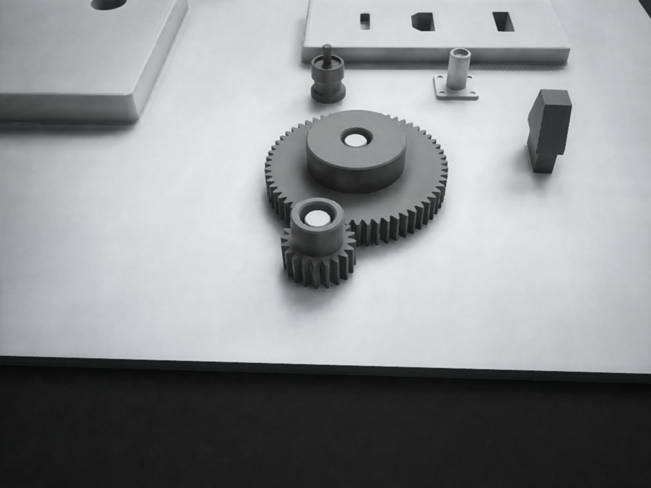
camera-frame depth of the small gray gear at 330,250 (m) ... 0.185
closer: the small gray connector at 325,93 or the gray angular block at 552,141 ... gray angular block
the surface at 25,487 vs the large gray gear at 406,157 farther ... large gray gear at 406,157
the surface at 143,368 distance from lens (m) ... 0.178
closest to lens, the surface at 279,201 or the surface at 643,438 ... surface at 643,438
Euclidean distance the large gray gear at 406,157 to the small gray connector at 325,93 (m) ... 0.059
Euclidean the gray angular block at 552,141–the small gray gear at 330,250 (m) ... 0.091
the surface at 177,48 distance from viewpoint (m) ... 0.298
